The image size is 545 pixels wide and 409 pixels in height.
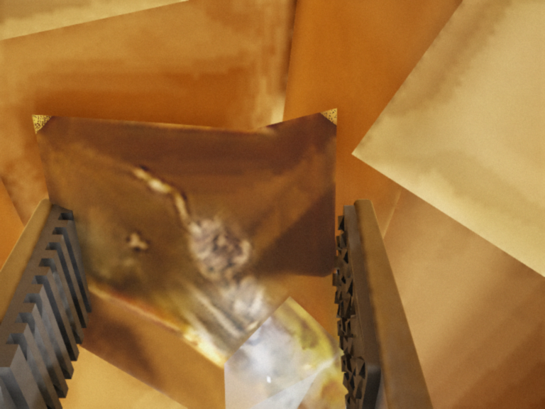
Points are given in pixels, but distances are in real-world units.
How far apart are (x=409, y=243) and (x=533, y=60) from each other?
70mm

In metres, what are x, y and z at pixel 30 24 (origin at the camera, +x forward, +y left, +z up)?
(0.066, 0.027, 0.020)

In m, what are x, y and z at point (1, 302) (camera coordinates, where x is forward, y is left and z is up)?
(0.095, 0.043, -0.016)

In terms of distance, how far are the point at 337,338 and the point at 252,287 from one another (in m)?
0.027

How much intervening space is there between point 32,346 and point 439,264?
3.22 inches

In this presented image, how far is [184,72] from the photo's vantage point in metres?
0.137

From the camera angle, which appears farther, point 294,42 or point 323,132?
point 294,42

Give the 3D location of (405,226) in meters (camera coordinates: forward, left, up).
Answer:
(0.126, -0.028, -0.005)

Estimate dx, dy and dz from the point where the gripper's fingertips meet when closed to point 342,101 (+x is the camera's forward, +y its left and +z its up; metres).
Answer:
(0.004, -0.028, 0.030)

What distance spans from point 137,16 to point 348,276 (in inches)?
2.68

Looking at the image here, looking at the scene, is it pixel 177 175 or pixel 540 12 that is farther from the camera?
pixel 177 175

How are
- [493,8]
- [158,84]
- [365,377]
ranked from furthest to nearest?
[158,84], [365,377], [493,8]

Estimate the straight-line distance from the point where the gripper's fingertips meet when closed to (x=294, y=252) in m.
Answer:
0.018

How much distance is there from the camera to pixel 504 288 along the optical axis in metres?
0.120

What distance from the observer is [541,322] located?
0.120 m

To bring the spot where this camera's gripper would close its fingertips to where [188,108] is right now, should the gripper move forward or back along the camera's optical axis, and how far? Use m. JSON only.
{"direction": "forward", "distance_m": 0.024}

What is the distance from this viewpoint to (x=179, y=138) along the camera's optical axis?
0.109 meters

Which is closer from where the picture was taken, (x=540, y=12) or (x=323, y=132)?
(x=540, y=12)

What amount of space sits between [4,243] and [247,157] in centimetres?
7.4

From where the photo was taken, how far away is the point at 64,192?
4.34 inches

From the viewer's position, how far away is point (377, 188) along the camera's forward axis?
0.124 metres

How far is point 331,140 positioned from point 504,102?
5.8 cm

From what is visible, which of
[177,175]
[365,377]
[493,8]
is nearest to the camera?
[493,8]

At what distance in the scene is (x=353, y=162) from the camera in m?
0.131

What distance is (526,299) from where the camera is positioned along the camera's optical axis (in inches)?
4.65

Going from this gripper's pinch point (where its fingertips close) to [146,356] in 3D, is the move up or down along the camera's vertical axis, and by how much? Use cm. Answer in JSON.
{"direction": "down", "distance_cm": 2.5}

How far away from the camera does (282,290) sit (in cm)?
12.5
